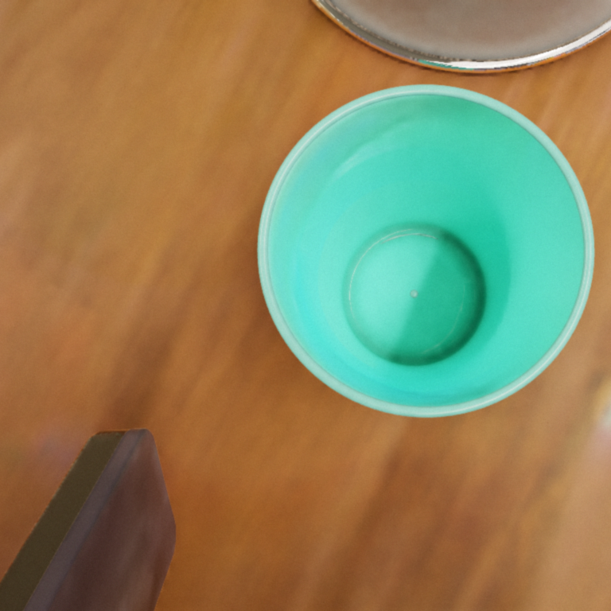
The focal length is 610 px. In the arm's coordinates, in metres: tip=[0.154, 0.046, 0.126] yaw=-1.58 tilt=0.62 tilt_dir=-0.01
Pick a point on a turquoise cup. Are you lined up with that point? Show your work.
Turquoise cup: pixel (449, 292)
Going straight down, the gripper lands at: (410, 410)
Error right in the picture: about 0.010 m
Error up in the picture: about 0.029 m
Picture right, in the arm's axes = (cos(yaw), sin(yaw)) = (cos(-1.58), sin(-1.58)) = (-0.009, -1.000)
Picture up, in the arm's axes = (-sin(yaw), cos(yaw)) = (1.000, -0.009)
Move = error right * picture right + error up * picture up = 0.010 * (-0.009, -1.000) + 0.029 * (1.000, -0.009) = (0.029, -0.010) m
Target = tip + move = (0.154, 0.046) + (0.029, -0.010) = (0.183, 0.036) m
Distance to move = sqrt(0.029^2 + (-0.010)^2) = 0.031 m
Lined up (within 0.02 m)? 0.031 >= 0.02, so no
